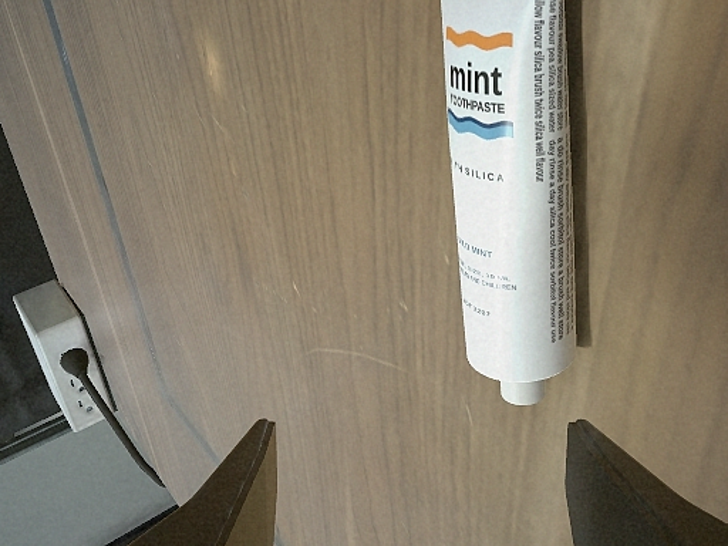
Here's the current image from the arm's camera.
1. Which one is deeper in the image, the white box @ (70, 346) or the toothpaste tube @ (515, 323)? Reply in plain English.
The white box is deeper.
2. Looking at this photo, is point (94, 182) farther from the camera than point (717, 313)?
yes
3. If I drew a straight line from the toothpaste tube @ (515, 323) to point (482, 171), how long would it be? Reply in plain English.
Estimated: 3.2 cm.
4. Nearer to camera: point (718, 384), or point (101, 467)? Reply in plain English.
Point (718, 384) is closer to the camera.
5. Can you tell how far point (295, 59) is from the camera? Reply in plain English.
About 23.2 cm from the camera.
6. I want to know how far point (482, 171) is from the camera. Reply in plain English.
I'd say 15.5 cm.
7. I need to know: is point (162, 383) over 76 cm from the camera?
no
